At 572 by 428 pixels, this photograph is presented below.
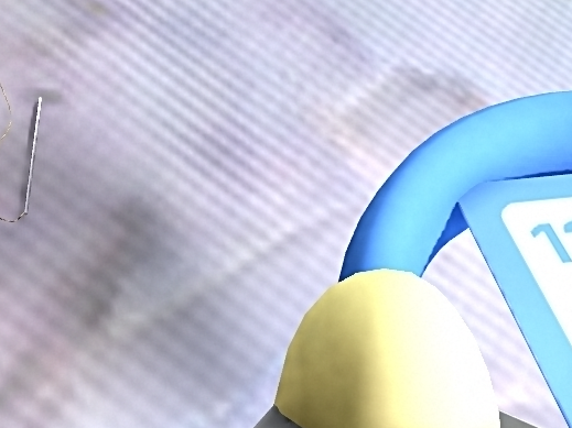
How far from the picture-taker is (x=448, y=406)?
0.267 feet

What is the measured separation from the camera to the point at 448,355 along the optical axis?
0.085 meters

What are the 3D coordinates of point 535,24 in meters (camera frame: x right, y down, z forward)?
(0.098, -0.075, 0.394)

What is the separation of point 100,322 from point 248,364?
0.039 metres

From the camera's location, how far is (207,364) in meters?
0.253

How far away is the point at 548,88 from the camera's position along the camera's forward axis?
14.65 inches

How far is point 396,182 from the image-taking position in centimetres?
13.0

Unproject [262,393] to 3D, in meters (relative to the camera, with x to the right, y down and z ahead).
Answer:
(-0.006, 0.045, 0.254)

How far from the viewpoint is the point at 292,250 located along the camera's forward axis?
0.931 ft

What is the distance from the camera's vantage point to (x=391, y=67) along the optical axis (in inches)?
13.63

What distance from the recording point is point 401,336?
85mm

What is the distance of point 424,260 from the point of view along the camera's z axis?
133 mm

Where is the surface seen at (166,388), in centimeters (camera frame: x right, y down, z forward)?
(-2.9, 4.2, 24.5)

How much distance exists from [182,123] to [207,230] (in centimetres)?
3.8
